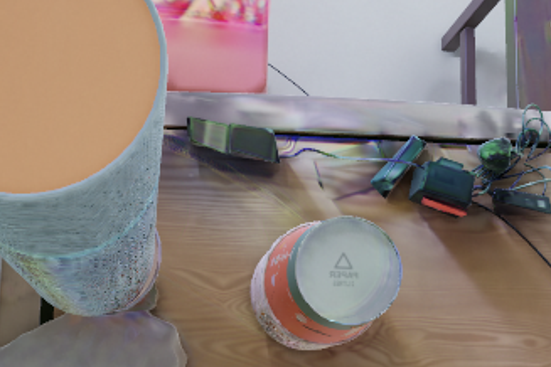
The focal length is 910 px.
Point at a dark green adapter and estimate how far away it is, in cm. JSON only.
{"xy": [235, 145], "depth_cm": 130.9}
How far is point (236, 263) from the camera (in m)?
1.32
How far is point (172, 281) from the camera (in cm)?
131.2
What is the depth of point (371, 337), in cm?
132.7
